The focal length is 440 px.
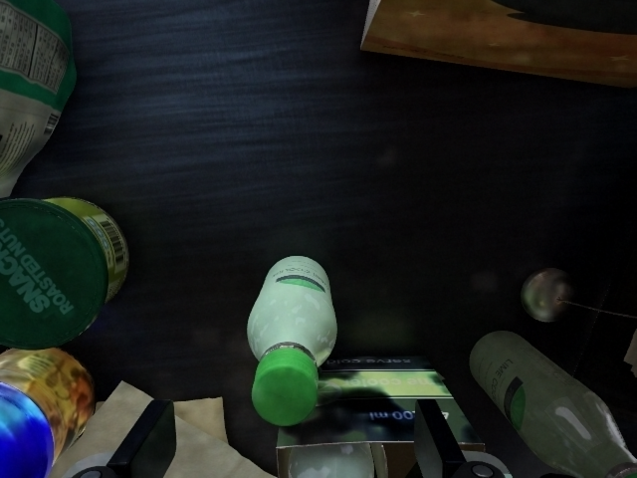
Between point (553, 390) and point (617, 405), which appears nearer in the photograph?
point (553, 390)

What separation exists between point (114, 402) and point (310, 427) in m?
0.164

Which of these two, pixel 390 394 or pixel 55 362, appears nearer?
pixel 390 394

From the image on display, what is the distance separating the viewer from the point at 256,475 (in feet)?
1.127

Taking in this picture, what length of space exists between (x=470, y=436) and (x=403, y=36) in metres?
0.229

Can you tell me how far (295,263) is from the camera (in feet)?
0.979

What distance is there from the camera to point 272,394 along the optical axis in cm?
16.8

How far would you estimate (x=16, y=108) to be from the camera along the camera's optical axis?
25.0 cm

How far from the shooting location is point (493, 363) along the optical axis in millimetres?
304

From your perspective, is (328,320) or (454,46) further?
(454,46)

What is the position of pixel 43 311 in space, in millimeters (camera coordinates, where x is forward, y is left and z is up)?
(260, 161, -42)

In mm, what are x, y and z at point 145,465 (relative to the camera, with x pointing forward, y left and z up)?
(132, 52, -68)

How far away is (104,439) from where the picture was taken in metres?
0.330

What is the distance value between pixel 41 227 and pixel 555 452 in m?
0.306

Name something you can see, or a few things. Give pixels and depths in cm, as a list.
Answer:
- bottle (529, 376): 26.8 cm

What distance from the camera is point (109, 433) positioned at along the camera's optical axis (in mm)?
329

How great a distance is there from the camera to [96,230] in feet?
0.949

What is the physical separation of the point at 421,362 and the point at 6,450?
0.276m
